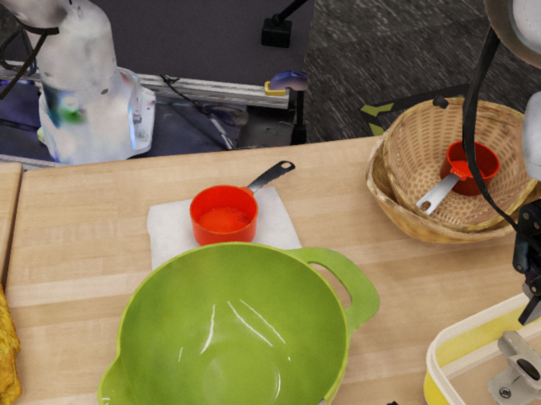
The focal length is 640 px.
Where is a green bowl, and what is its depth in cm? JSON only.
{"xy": [181, 332], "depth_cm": 58.8}
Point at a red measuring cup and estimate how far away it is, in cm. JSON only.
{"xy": [232, 212], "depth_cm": 71.6}
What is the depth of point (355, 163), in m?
0.791
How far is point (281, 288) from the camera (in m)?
0.594
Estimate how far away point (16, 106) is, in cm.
112.3
